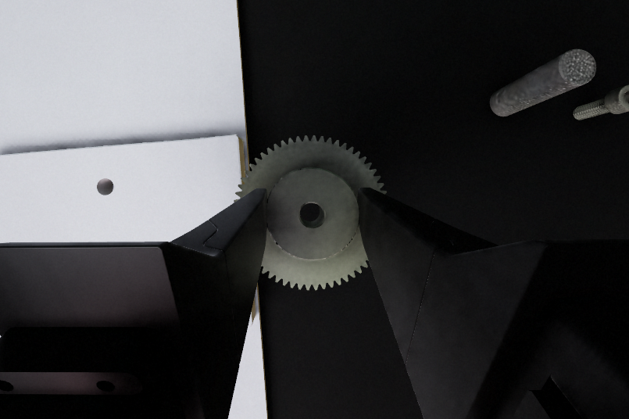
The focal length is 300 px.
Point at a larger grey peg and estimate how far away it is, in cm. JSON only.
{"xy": [568, 76], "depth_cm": 13.0}
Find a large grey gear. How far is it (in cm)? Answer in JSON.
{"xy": [337, 234], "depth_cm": 10.9}
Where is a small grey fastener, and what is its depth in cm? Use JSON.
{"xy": [619, 104], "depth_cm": 15.1}
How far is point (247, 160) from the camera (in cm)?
17.7
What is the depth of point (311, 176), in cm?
11.0
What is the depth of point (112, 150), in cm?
16.5
